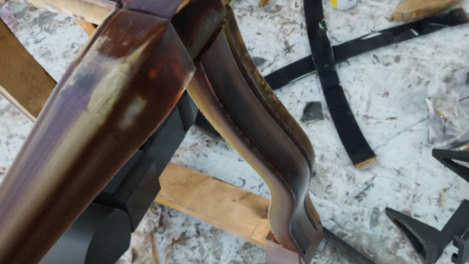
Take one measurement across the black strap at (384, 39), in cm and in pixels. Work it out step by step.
Physical size ≈ 26.8 cm
Endpoints: (333, 55), (467, 14)
Size in the image = √((467 − 333)² + (55 − 14)²) = 140 px
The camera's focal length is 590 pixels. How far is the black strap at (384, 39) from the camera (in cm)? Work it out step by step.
Distance from the camera = focal length × physical size / size in the image = 590 × 26.8 / 140 = 112.9 cm
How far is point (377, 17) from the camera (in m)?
1.16
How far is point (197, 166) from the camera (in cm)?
100.9
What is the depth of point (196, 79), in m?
0.49
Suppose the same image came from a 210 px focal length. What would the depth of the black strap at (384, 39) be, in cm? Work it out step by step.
Distance from the camera = focal length × physical size / size in the image = 210 × 26.8 / 140 = 40.2 cm
